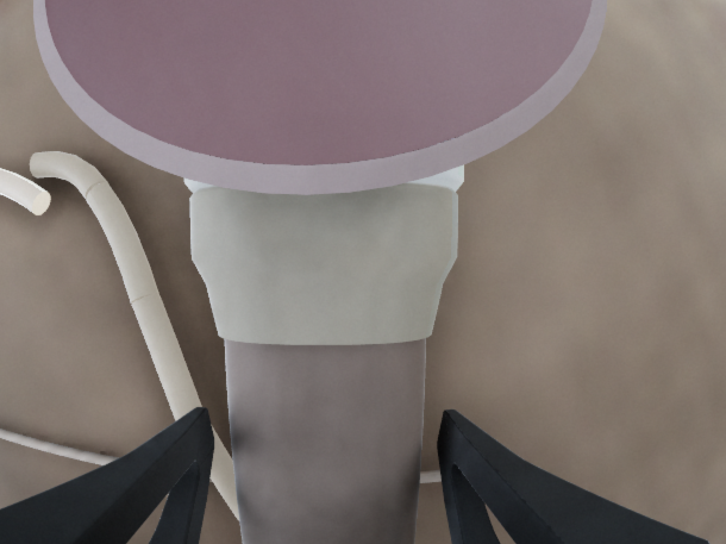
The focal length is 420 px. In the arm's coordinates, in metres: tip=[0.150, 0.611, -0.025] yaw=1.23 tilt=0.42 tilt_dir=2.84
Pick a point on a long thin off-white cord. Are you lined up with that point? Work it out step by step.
Long thin off-white cord: pixel (62, 450)
Going straight down, the gripper lands at: (327, 408)
Error right in the picture ≈ -0.100 m
Error up in the picture ≈ -0.030 m
Picture right, in the arm's axes = (cos(yaw), sin(yaw)) = (cos(1.23), sin(1.23)) = (0.334, 0.942)
Picture up, in the arm's axes = (-sin(yaw), cos(yaw)) = (-0.942, 0.334)
Move = error right * picture right + error up * picture up = -0.100 * (0.334, 0.942) + (-0.030) * (-0.942, 0.334) = (-0.005, -0.104) m
Goal = tip + move = (0.150, 0.611) + (-0.005, -0.104) = (0.145, 0.507) m
Distance to move = sqrt((-0.005)^2 + (-0.104)^2) = 0.104 m
Lined up (within 0.02 m)? 0.104 >= 0.02, so no
